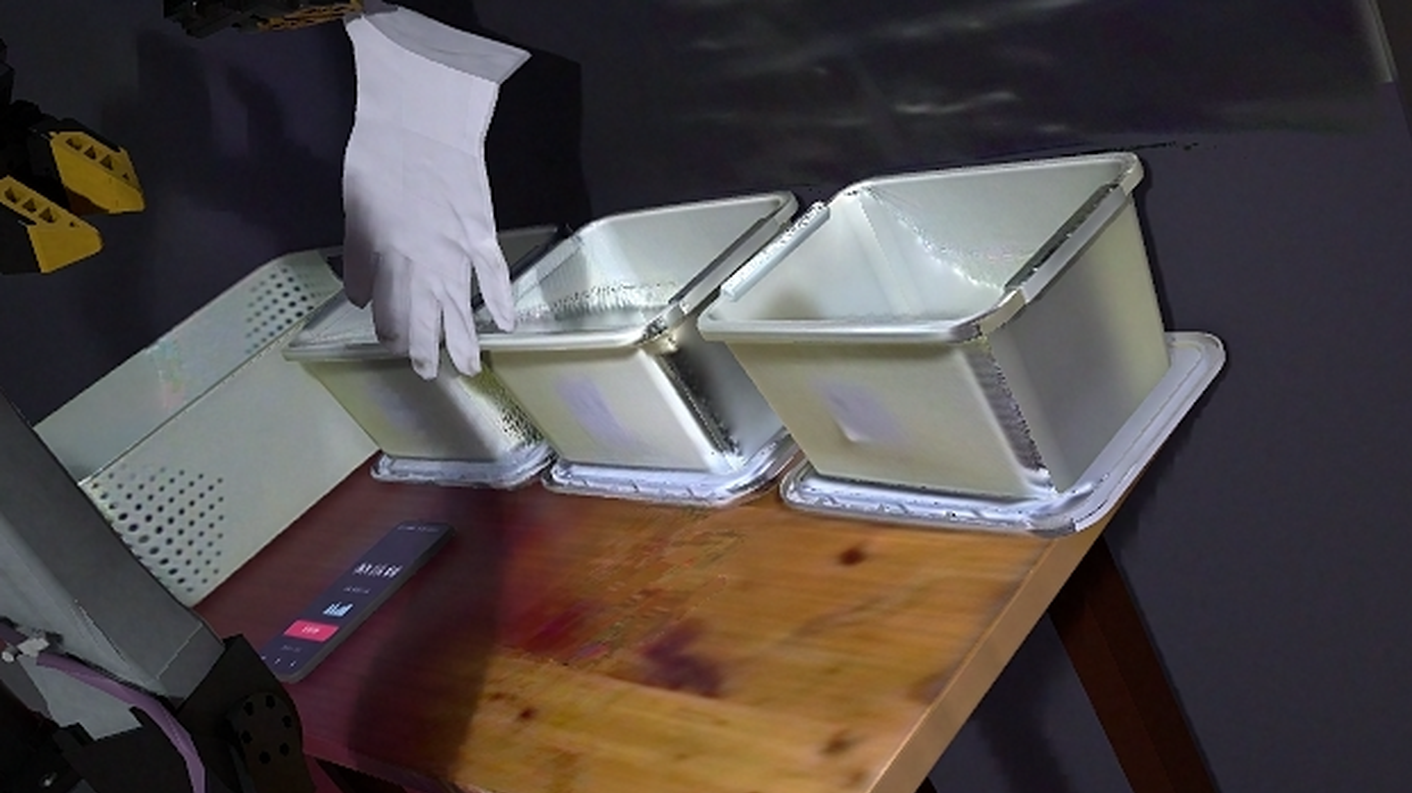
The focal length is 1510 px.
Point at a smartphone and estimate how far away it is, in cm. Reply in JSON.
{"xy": [310, 644], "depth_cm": 104.5}
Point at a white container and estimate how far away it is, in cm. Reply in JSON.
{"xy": [928, 312], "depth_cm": 97.7}
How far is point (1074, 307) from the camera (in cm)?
77.9
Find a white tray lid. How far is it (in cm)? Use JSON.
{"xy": [949, 505], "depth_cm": 83.9}
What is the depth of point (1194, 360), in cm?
85.7
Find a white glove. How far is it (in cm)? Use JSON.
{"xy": [396, 232], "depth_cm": 100.3}
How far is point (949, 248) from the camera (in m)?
0.93
